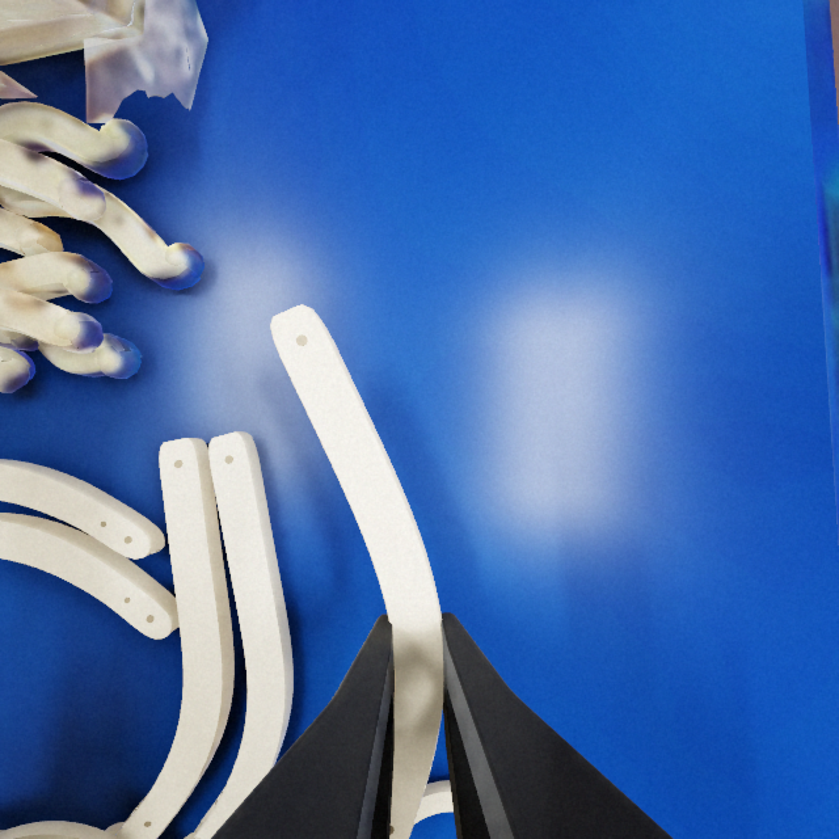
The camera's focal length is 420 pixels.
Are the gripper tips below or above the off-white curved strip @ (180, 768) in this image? above
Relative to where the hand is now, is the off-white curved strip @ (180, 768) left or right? left
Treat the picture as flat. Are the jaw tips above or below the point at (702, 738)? above
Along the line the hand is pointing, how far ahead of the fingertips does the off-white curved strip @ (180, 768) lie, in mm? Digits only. 11
